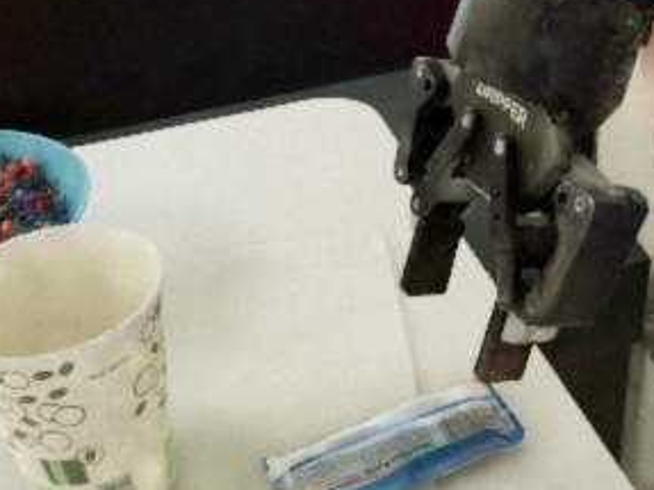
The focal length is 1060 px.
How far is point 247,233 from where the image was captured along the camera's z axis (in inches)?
26.17

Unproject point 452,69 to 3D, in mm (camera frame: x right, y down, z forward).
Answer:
(54, -77, 456)

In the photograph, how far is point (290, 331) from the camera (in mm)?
582

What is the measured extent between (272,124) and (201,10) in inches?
20.79

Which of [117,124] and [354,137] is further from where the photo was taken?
[117,124]

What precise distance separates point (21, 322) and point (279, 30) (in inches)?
33.63

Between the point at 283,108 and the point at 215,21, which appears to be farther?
the point at 215,21

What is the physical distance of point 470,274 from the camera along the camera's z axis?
0.610 meters

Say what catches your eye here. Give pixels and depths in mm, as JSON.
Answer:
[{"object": "paper cup", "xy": [55, 363], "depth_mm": 414}, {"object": "blue silver wrapped bar", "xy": [440, 431], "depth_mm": 494}]

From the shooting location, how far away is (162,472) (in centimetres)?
49.1

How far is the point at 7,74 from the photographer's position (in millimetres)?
1234

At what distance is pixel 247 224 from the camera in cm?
67.3

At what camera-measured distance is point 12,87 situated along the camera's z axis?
1242mm

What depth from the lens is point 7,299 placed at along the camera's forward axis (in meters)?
0.481

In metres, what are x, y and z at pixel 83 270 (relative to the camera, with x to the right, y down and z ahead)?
(-0.107, 0.011, 0.489)

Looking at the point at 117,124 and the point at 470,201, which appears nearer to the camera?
the point at 470,201

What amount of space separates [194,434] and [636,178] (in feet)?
2.050

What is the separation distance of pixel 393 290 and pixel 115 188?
0.224 meters
